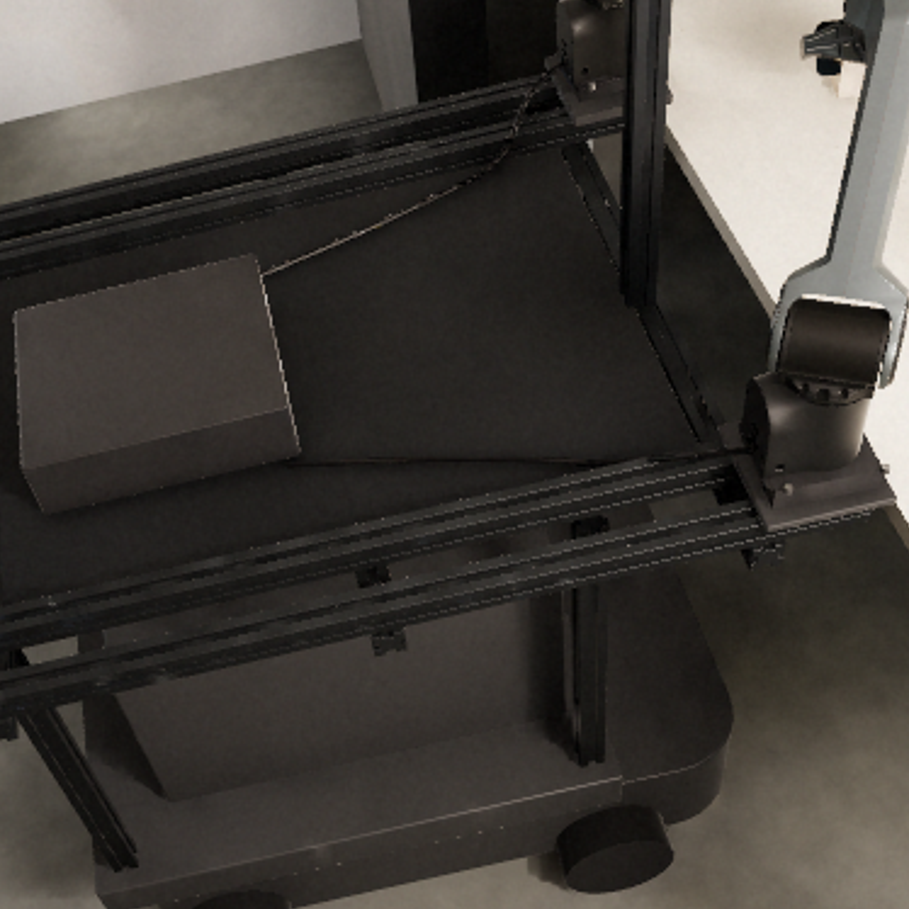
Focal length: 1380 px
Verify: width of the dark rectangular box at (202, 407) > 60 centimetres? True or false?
False
